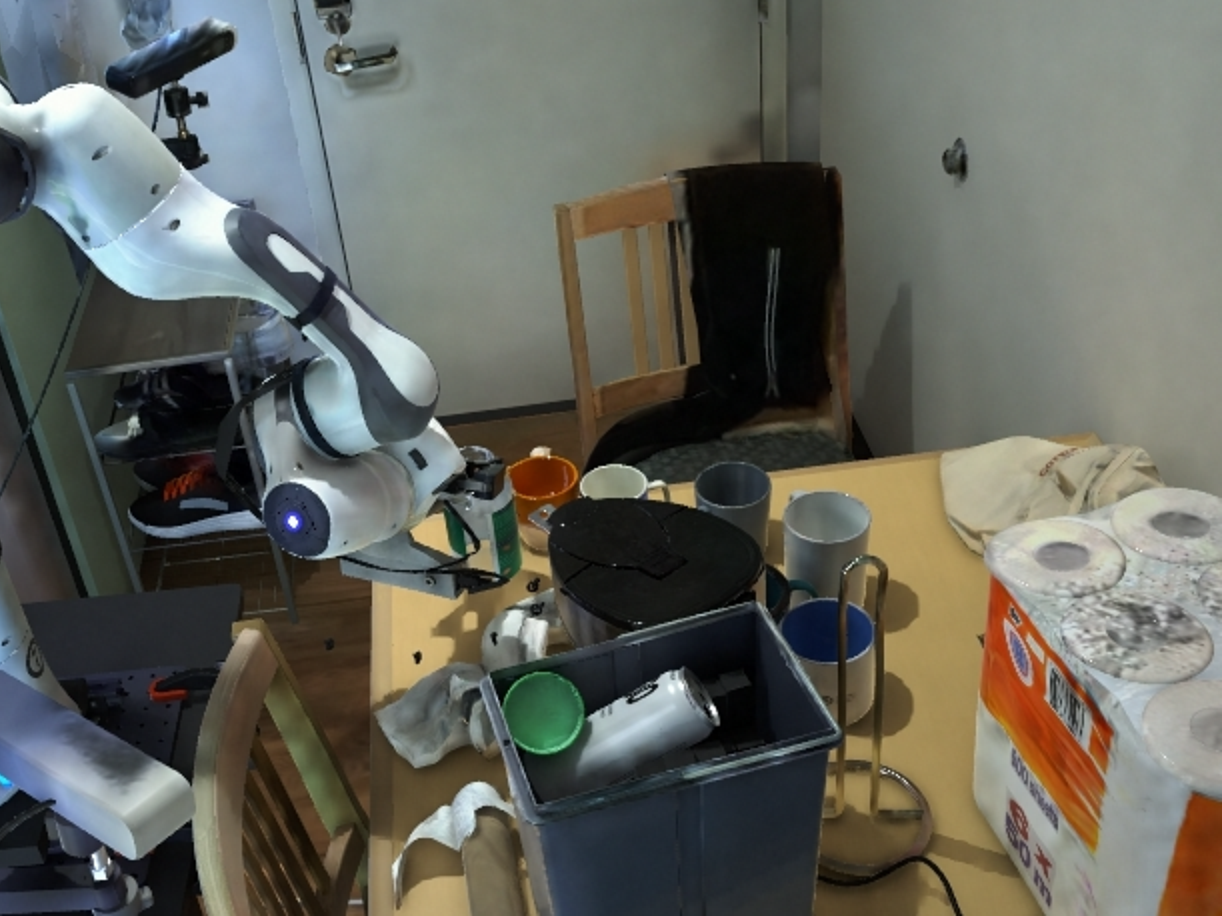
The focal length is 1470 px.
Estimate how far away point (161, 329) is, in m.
2.648
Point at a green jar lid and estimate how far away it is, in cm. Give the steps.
Pixel: (557, 703)
Edges: (543, 672), (543, 754)
Apparent size = 754 - 672 = 82 px
Actual size ≈ 6.0 cm
Distance = focal length × actual size / apparent size = 1470 × 6.0 / 82 = 107.6 cm
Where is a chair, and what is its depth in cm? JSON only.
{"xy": [241, 701], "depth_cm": 149.2}
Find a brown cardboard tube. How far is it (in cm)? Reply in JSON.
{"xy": [481, 829], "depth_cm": 136.5}
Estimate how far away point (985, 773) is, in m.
1.333
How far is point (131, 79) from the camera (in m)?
1.591
